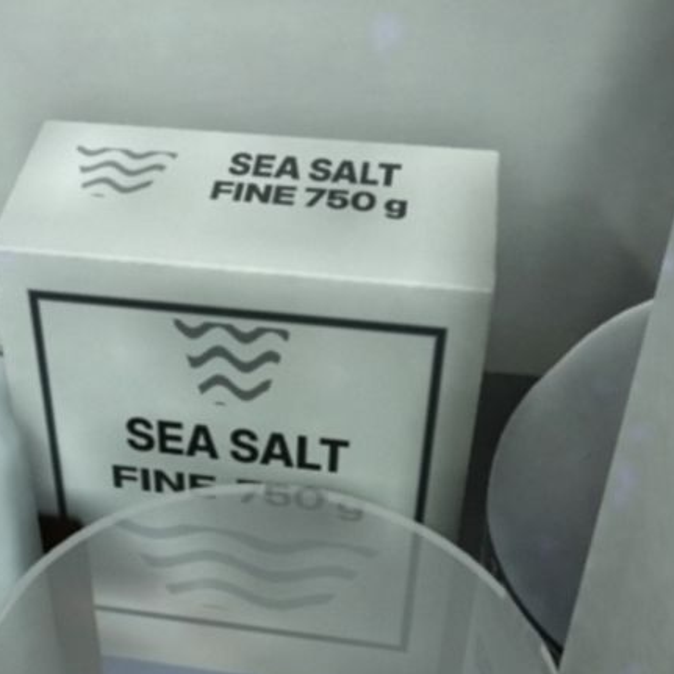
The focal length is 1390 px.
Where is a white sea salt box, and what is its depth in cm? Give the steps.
Pixel: (193, 282)
Opposite edges: (0, 336), (484, 354)
Size in pixels = sqrt((484 - 0)^2 + (354 - 336)^2) = 484 px
True size: about 10.0 cm
Distance from the camera = focal length * true size / size in pixels = 1390 * 10.0 / 484 = 28.7 cm
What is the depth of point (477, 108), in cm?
32.2
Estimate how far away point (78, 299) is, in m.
0.28
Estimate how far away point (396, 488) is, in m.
0.30
